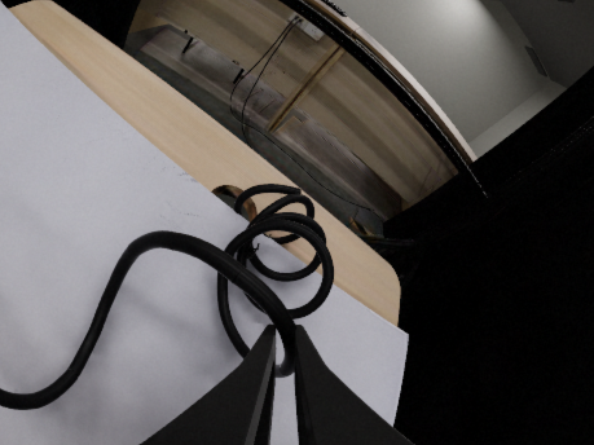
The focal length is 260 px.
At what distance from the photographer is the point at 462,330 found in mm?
893

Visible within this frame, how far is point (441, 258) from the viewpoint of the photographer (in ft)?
4.105

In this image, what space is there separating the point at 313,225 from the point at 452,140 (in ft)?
4.153

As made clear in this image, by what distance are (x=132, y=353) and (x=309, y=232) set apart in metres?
0.136

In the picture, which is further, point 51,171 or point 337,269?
point 337,269

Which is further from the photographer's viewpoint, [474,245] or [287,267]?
[474,245]

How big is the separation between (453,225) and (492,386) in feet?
2.241

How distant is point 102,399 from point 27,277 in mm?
87

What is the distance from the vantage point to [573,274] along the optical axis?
541 millimetres

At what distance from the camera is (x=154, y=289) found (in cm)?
15.0

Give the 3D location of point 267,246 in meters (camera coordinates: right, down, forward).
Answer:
(-0.026, 0.021, 0.222)

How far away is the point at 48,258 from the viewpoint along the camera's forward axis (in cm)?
11.1

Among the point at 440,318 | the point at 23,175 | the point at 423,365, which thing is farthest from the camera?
the point at 440,318

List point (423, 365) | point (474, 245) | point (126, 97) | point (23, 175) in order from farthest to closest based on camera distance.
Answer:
point (474, 245) → point (423, 365) → point (126, 97) → point (23, 175)

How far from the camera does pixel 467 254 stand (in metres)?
1.129

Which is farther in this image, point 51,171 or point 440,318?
point 440,318

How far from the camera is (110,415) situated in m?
0.093

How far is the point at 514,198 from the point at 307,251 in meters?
1.003

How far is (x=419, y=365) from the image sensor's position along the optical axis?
957 mm

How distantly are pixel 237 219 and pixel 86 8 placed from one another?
4.668ft

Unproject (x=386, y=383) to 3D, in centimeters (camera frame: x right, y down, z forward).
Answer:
(9.2, 16.7, 22.3)

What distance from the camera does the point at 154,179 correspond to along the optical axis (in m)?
0.185

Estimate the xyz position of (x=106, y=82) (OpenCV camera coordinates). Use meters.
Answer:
(-0.216, -0.157, 0.208)
